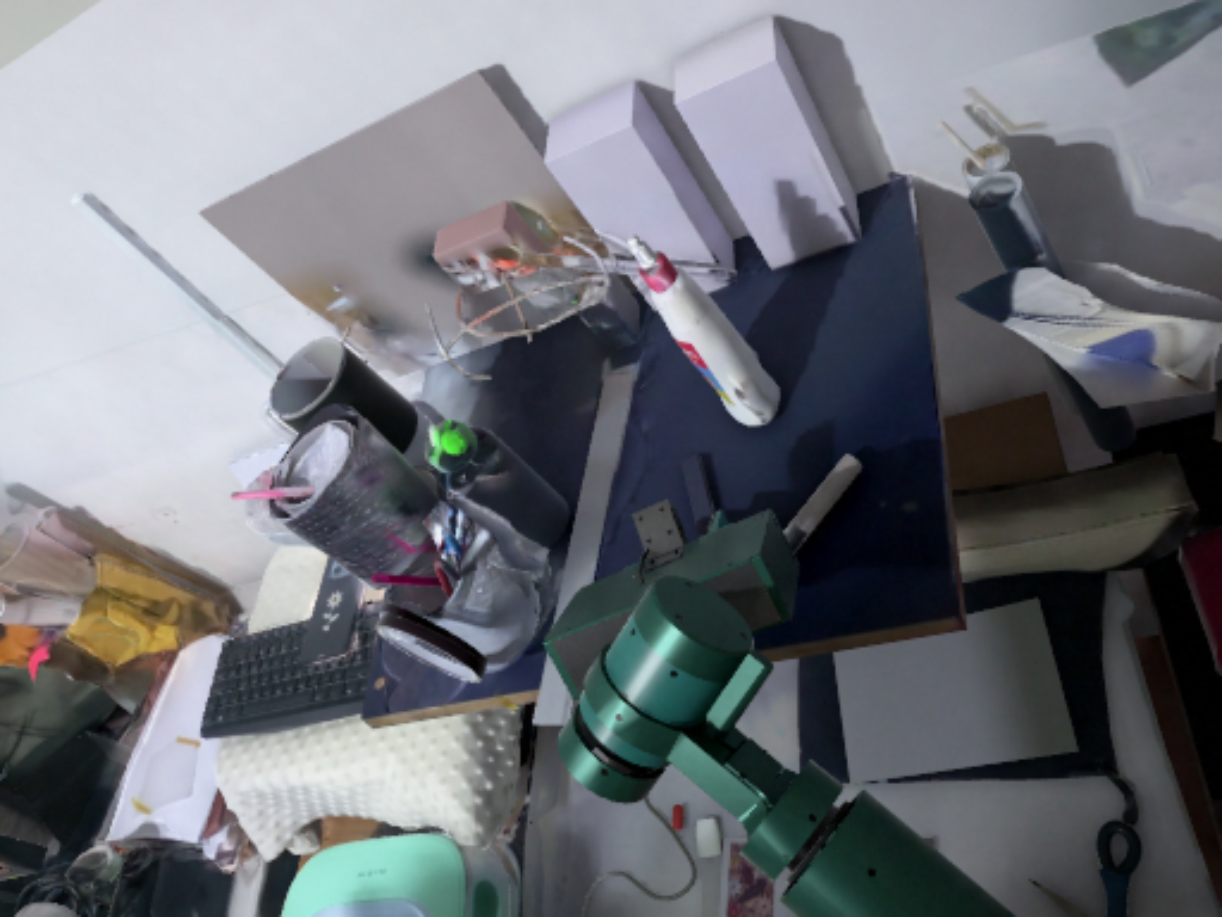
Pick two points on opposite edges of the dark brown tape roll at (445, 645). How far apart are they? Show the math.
Physical size ≈ 8.9 cm
Edge pixels: (377, 621), (484, 675)
Apparent size = sqrt((484 - 377)^2 + (675 - 621)^2) = 120 px
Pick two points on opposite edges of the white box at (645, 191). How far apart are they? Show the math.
Physical size ≈ 9.8 cm
Edge pixels: (592, 224), (687, 167)
Apparent size = sqrt((687 - 592)^2 + (224 - 167)^2) = 111 px
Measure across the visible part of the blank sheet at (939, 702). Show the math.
Physical size ≈ 21.1 cm
Edge pixels: (842, 725), (1059, 674)
Apparent size = sqrt((1059 - 842)^2 + (725 - 674)^2) = 223 px
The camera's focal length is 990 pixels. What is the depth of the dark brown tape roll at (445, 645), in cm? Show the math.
Distance from the camera = focal length * physical size / apparent size = 990 * 8.9 / 120 = 73.4 cm
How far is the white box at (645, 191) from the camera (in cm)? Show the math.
Distance from the camera = focal length * physical size / apparent size = 990 * 9.8 / 111 = 87.4 cm
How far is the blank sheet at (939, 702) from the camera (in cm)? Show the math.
Distance from the camera = focal length * physical size / apparent size = 990 * 21.1 / 223 = 93.7 cm
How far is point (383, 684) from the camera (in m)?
0.88
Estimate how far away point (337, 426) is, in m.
0.76
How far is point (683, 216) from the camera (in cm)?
85.4
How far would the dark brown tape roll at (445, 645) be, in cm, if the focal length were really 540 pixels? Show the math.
Distance from the camera = focal length * physical size / apparent size = 540 * 8.9 / 120 = 40.0 cm
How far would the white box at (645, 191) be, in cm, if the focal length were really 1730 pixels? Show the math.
Distance from the camera = focal length * physical size / apparent size = 1730 * 9.8 / 111 = 152.7 cm
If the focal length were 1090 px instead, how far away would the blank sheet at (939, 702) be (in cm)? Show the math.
Distance from the camera = focal length * physical size / apparent size = 1090 * 21.1 / 223 = 103.1 cm
